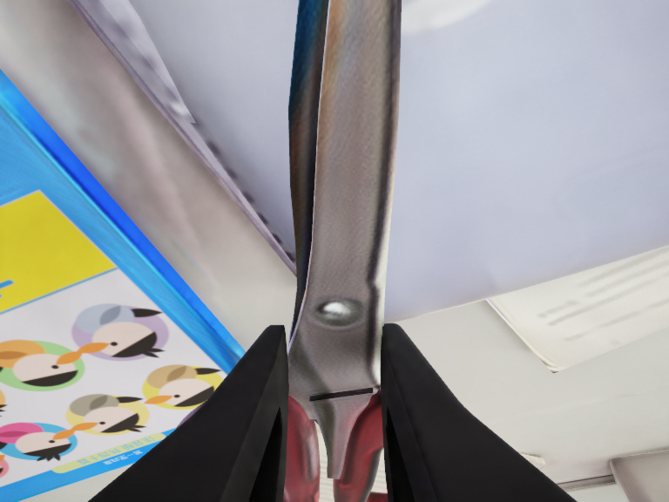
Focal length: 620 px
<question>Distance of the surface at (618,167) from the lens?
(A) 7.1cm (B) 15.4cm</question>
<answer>B</answer>
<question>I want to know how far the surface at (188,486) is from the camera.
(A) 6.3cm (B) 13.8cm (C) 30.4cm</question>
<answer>A</answer>
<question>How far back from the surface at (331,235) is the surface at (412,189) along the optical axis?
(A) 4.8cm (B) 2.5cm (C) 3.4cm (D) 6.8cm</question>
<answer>D</answer>
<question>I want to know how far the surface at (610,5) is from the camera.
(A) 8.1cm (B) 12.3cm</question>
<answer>B</answer>
